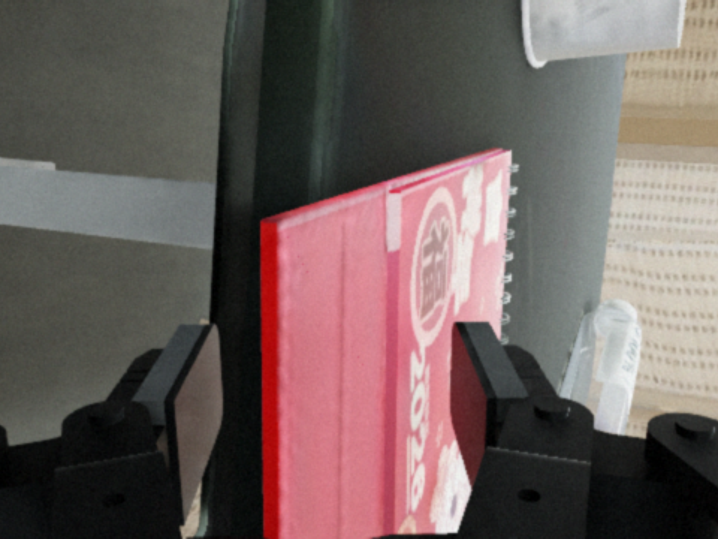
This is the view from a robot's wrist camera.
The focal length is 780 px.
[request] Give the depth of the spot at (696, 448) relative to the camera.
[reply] 10.1 centimeters
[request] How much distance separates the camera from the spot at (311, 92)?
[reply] 20.5 centimeters
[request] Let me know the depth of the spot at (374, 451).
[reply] 24.6 centimeters
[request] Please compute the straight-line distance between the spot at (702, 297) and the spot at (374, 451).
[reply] 103.6 centimeters
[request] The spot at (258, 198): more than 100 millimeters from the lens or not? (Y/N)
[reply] Y
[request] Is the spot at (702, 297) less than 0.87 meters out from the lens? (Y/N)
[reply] N
